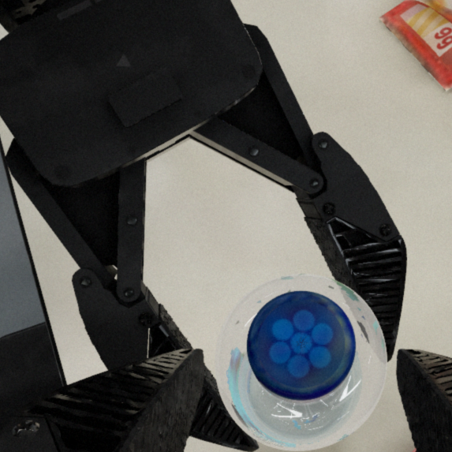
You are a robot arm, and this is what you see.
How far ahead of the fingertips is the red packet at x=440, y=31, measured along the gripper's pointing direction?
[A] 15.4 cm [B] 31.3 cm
[B]
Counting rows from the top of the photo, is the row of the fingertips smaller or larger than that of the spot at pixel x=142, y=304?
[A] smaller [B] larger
[B]
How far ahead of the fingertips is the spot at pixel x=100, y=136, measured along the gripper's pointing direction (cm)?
2.5 cm
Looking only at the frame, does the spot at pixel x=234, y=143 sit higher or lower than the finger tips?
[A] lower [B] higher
[B]
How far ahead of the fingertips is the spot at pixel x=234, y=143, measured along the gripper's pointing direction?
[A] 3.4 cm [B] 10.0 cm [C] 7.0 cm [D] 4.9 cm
[D]
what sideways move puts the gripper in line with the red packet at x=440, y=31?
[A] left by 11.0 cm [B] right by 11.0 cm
[B]
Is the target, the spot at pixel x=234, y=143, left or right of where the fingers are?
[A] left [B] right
[A]
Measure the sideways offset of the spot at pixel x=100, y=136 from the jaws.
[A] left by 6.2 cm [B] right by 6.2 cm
[A]
